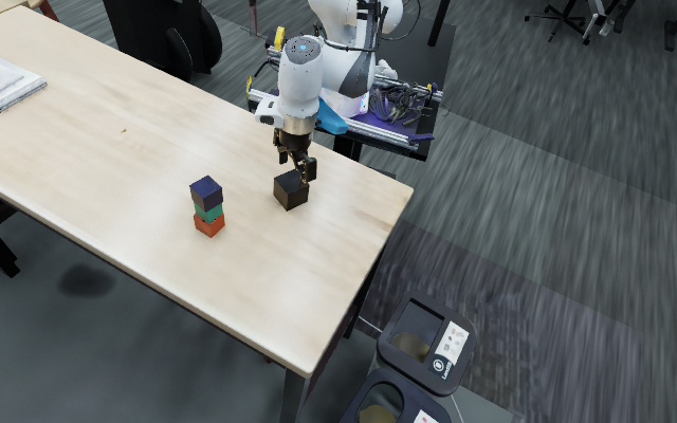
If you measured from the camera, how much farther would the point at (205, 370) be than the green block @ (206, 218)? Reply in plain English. Along the optical axis, the point at (205, 370) lies beyond the green block @ (206, 218) by 2.7 ft.
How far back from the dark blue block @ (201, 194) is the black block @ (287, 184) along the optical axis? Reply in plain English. How much farther the black block @ (287, 184) is than the dark blue block @ (201, 194) from the camera: 0.5 ft.
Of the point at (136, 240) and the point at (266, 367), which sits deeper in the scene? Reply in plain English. Between the point at (136, 240) and the point at (266, 367), the one lying at greater depth is the point at (266, 367).
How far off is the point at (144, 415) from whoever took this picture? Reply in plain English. The depth at the point at (144, 415) is 5.5 ft.
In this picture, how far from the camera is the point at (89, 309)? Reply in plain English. In camera coordinates, the point at (89, 309) has a depth of 6.2 ft.
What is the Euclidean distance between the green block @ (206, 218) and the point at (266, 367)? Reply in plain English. Going straight from the green block @ (206, 218) to the point at (266, 367) covers 3.5 ft.
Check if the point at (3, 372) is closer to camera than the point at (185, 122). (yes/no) no
